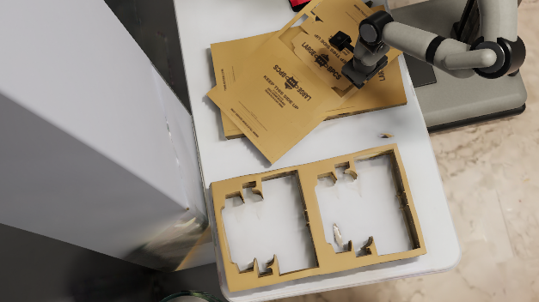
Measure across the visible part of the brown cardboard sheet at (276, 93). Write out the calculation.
Actual size ≈ 21.9 cm
Endpoints: (242, 126), (299, 72)
Size in pixels = √((299 - 242)² + (126 - 72)²) = 79 px
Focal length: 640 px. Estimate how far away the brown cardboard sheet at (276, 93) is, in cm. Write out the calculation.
Distance = focal length × actual size / size in pixels = 640 × 21.9 / 79 = 177.4 cm
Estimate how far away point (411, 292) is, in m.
2.282
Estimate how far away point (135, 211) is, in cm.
141.8
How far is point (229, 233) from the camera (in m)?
1.716
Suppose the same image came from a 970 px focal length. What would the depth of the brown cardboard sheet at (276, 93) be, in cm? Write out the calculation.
Distance = focal length × actual size / size in pixels = 970 × 21.9 / 79 = 268.9 cm
